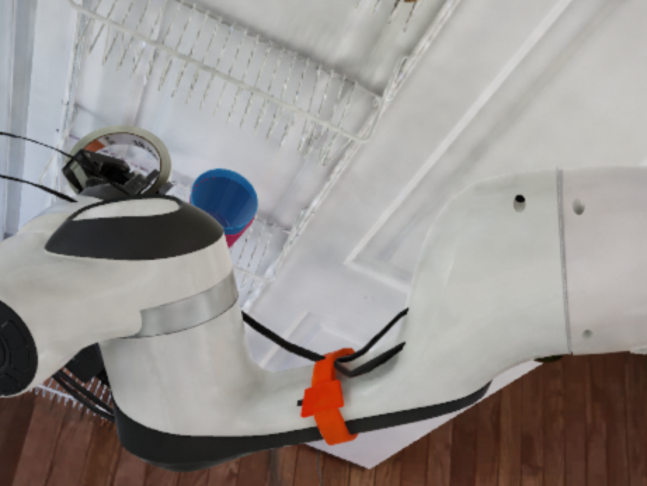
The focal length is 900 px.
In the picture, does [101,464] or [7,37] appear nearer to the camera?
[7,37]

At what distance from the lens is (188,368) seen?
0.564 m

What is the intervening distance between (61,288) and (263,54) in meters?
0.440

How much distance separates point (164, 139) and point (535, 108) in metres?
0.447

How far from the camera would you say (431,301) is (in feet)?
1.654

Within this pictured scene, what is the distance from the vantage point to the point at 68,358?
0.572 metres

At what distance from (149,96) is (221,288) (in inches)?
20.20

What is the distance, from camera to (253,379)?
60.1cm

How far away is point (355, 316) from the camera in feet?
4.291

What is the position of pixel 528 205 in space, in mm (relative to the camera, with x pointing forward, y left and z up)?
(484, -111, 20)

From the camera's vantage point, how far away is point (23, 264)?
1.815ft

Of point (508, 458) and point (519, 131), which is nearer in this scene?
point (519, 131)

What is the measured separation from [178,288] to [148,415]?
0.293ft

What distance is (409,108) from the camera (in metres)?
0.911

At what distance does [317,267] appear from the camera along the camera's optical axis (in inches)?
48.07

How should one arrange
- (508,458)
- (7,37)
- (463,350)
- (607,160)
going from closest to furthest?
(463,350) → (607,160) → (7,37) → (508,458)

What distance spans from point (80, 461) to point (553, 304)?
1394mm

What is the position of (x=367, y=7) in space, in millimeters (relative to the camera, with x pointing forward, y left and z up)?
(828, -40, 215)

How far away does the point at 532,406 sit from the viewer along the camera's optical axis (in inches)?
81.60

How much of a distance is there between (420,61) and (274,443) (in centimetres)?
42.5

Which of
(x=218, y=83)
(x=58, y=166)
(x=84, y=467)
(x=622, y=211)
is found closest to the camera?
(x=622, y=211)

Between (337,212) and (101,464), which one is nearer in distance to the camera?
(337,212)

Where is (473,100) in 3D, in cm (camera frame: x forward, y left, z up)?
(87.5, -14.6, 13.9)
